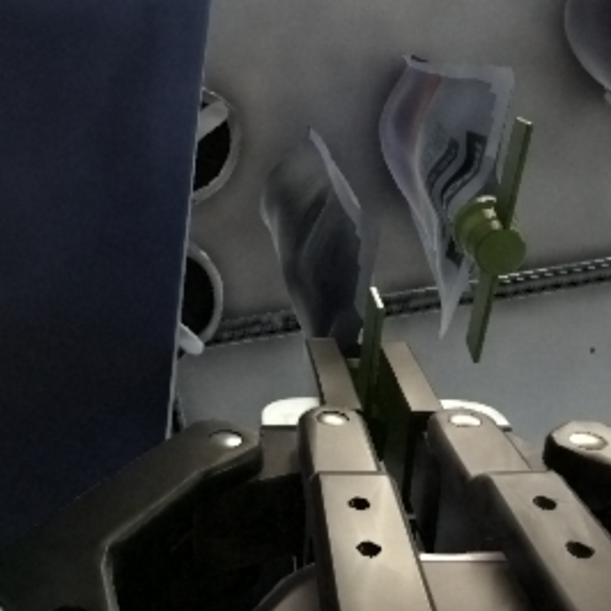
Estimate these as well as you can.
<question>Estimate the distance from the camera to the snack pouch at (x=462, y=129). Measure in metres.</question>
<answer>0.216 m</answer>
<question>For alignment with the snack pouch at (x=462, y=129), is a rightward move of the end effector required?</question>
<answer>yes</answer>
